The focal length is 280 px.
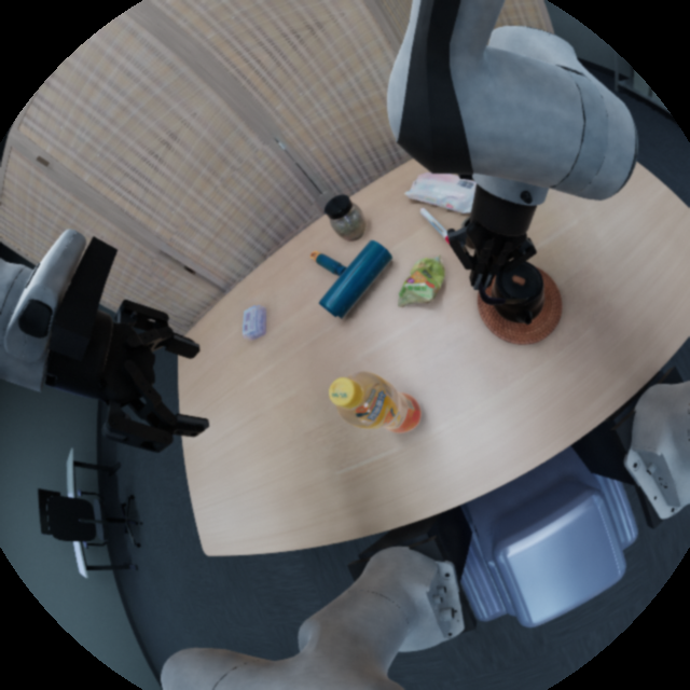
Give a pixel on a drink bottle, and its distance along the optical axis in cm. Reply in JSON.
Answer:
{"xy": [395, 403], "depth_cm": 31.6}

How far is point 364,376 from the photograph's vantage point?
30.2 centimetres

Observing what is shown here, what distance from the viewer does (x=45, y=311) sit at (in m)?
0.089

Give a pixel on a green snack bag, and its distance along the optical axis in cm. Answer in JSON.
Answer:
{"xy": [424, 278], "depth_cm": 48.0}

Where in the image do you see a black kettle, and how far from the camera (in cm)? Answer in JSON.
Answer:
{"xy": [502, 302], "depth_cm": 34.9}

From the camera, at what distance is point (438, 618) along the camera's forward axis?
239mm

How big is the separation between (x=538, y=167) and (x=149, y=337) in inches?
13.10

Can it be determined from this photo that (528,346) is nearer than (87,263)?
No

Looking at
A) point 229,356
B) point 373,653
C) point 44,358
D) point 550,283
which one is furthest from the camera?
point 229,356

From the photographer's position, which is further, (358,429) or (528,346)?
(358,429)

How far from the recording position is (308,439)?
21.14 inches

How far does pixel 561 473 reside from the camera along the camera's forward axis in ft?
1.352

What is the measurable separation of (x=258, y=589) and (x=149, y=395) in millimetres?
1789

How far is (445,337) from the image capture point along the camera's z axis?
1.533 feet

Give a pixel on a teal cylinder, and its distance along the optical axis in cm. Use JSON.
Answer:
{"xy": [346, 299], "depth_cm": 54.4}

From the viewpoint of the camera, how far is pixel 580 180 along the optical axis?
0.104 m

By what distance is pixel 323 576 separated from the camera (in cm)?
103.8

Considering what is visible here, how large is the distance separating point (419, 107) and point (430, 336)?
1.356ft

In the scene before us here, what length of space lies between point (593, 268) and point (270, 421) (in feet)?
2.466

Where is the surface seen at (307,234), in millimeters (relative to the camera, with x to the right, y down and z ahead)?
(-109, -323, 757)

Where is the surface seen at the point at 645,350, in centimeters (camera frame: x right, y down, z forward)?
(50.7, 1.0, 26.5)
